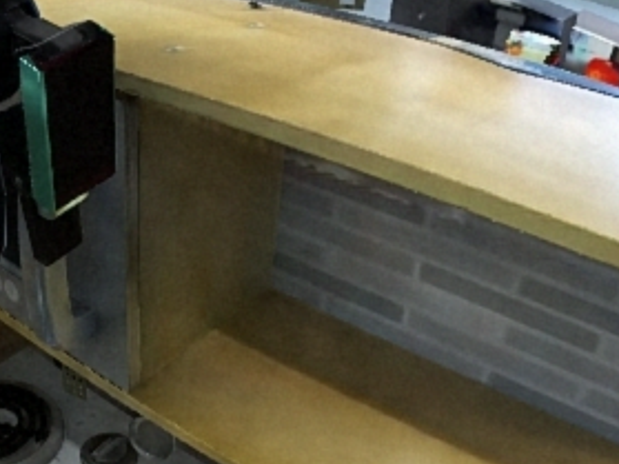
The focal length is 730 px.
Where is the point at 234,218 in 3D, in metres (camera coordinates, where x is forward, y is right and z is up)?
(0.400, -0.042, 0.007)

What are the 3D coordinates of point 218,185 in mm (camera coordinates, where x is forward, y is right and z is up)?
(374, -47, 24)

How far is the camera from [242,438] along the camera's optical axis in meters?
0.353

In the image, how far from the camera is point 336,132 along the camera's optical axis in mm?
247

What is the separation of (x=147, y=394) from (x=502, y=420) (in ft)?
0.637

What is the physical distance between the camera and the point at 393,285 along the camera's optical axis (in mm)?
419

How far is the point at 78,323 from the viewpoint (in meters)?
0.348

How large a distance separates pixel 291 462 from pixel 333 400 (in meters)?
0.052

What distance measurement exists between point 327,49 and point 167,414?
0.199 m

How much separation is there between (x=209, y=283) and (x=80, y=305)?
76 millimetres

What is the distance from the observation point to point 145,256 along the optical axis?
340 millimetres

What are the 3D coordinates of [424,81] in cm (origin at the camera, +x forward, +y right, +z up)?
(31.0, 5.1, 6.5)

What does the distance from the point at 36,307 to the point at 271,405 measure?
133 mm

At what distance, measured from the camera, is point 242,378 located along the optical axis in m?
0.392

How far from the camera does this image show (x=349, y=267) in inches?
17.00

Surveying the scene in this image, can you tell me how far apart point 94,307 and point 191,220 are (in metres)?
0.067

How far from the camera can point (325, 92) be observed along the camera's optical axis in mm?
282

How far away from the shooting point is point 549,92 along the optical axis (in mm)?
321
